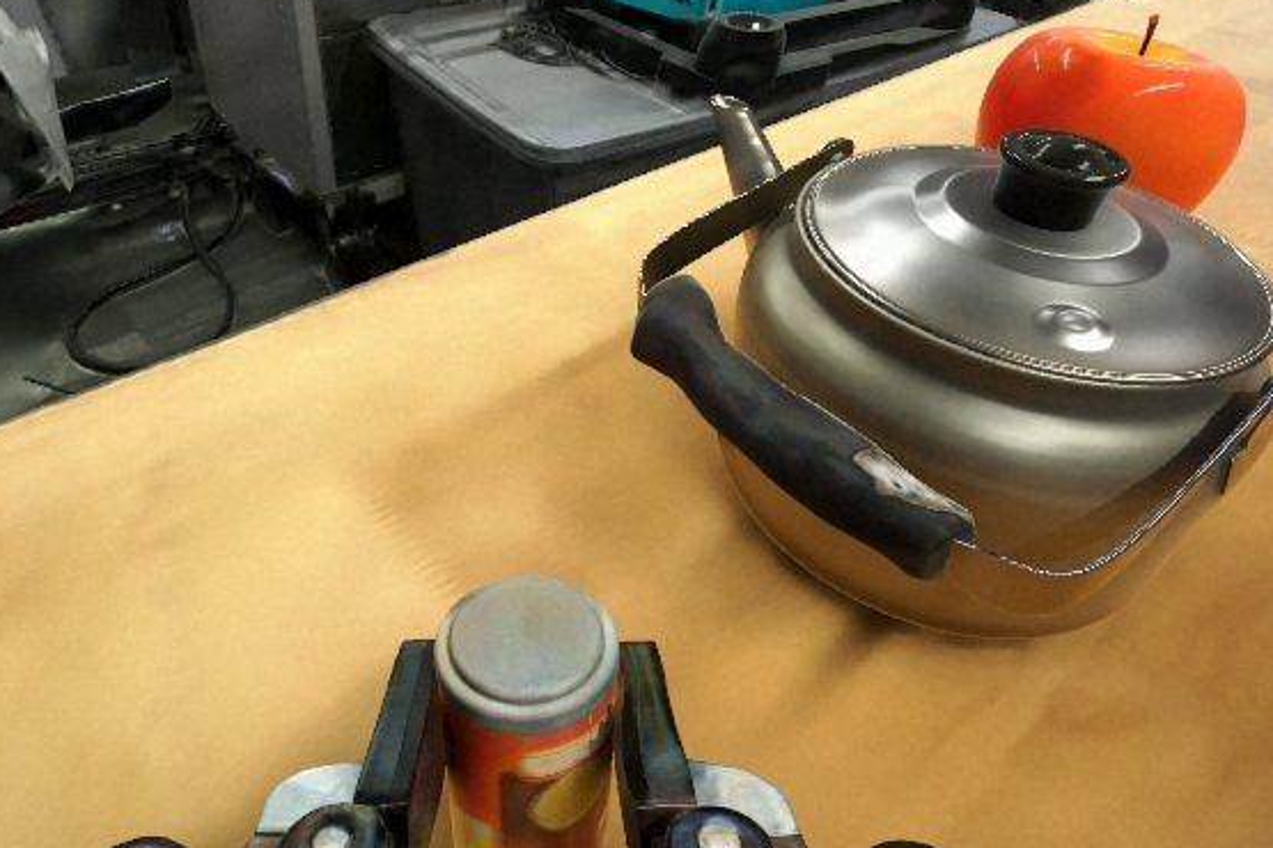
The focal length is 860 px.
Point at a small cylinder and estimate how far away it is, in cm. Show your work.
Position in the image: (508, 645)
Endpoints: (442, 729), (614, 729)
Span in the image = 614 - 442 = 172 px
Actual span ≈ 2.6 cm
Depth = focal length * actual span / span in the image = 860 * 2.6 / 172 = 13.0 cm
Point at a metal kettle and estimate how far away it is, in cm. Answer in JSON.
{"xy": [1088, 509], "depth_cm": 16.1}
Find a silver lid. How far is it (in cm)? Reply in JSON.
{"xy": [1118, 260], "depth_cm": 17.2}
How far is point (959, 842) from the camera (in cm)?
16.2
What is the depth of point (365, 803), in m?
0.10
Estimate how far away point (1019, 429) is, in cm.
16.0
